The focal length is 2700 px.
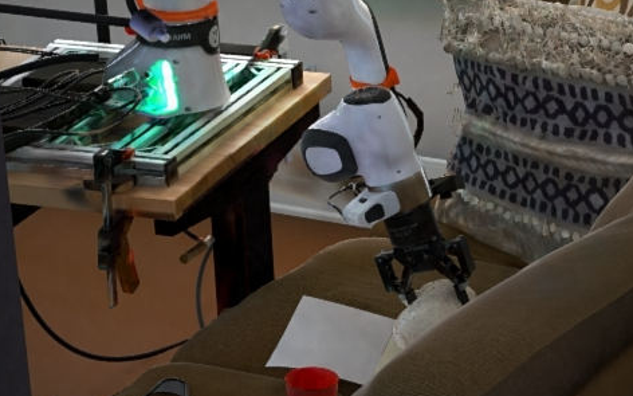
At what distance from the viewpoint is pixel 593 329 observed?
3236mm

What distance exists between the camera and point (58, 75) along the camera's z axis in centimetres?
434.5

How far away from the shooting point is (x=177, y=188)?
4.043 meters

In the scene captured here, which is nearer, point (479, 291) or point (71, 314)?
point (479, 291)

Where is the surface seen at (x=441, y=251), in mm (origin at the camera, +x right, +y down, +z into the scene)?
(183, 78, 3938)

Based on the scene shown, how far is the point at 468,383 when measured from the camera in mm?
2998

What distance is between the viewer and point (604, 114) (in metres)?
4.195

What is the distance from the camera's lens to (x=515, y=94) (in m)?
4.278

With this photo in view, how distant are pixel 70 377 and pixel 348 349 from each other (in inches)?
50.95

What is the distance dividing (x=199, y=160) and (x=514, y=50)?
53.8 cm

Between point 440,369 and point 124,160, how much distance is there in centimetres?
114.7

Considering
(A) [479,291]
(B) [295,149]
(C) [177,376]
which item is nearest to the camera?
(C) [177,376]

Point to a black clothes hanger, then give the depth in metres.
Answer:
[165,385], 3.947 metres

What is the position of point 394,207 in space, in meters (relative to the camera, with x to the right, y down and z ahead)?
(0.113, 0.014, 3.894)

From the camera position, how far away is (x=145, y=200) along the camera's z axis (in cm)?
401.2

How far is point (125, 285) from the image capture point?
4.099 m

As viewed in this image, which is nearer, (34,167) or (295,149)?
(34,167)

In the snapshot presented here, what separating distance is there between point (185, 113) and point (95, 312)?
133.3cm
